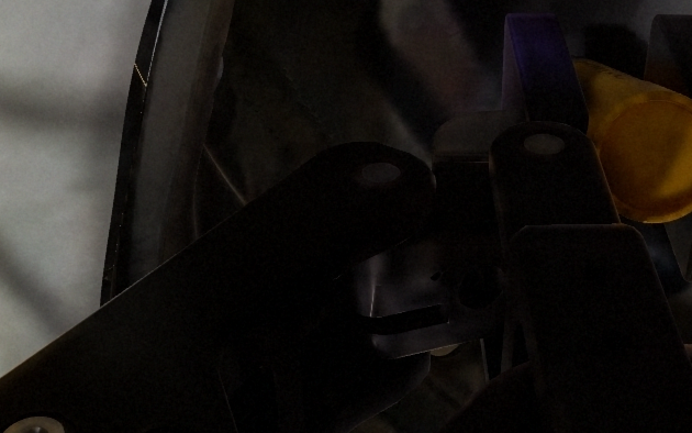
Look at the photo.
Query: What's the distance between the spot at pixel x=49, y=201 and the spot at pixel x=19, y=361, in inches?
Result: 1.0 inches
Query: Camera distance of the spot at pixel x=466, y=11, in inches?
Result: 7.7 inches
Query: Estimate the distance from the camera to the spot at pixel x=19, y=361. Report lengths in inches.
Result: 5.6 inches
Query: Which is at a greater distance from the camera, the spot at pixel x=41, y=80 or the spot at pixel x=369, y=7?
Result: the spot at pixel x=369, y=7
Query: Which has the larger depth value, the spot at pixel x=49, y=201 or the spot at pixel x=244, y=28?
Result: the spot at pixel x=244, y=28
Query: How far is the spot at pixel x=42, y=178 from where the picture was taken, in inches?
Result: 5.0 inches
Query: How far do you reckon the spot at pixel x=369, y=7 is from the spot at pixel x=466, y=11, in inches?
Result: 0.7 inches
